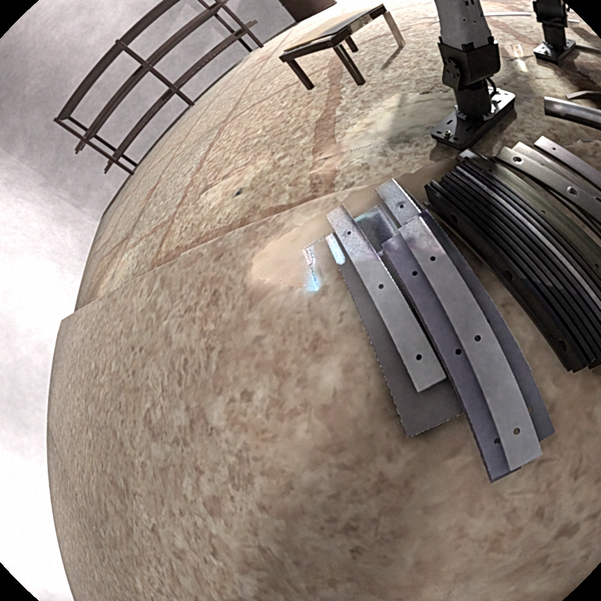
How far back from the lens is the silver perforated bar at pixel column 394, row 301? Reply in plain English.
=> Around 0.192 m.
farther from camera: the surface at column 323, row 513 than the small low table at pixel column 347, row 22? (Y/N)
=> N
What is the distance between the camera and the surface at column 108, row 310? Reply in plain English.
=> It's 0.658 m away.
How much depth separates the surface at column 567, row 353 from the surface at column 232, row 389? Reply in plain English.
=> 0.168 m behind.
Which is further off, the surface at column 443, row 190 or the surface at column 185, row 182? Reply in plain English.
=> That's the surface at column 185, row 182.
